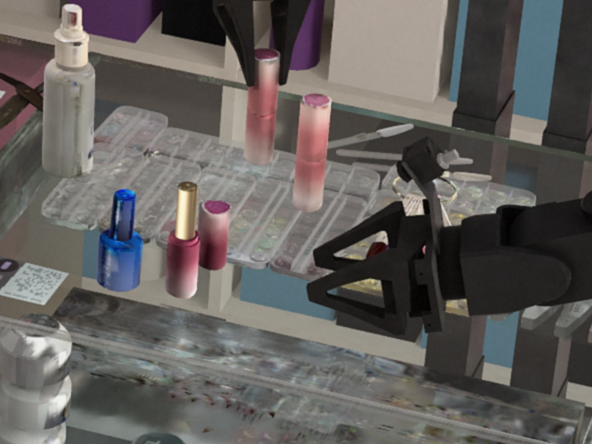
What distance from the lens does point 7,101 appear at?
97.60 inches

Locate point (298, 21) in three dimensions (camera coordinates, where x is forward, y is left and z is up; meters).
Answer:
(2.335, -0.002, 0.165)

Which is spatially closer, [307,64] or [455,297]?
[455,297]

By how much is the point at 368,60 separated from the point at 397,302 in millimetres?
1732

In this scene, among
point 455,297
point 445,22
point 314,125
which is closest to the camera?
point 455,297

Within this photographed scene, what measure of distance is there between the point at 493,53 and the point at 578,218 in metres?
0.70

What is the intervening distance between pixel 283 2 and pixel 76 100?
18.9 centimetres

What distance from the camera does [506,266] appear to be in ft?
6.98

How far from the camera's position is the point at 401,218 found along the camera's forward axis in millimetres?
2177

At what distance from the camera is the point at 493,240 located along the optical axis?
2.13 meters

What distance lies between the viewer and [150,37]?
12.988 ft

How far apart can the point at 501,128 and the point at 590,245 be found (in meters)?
0.77

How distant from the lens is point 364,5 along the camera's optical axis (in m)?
3.81

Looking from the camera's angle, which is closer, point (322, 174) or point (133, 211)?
point (133, 211)

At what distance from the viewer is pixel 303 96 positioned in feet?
7.58

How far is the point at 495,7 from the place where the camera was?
2.79 meters

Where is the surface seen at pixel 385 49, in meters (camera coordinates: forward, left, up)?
(3.833, -0.121, 0.233)
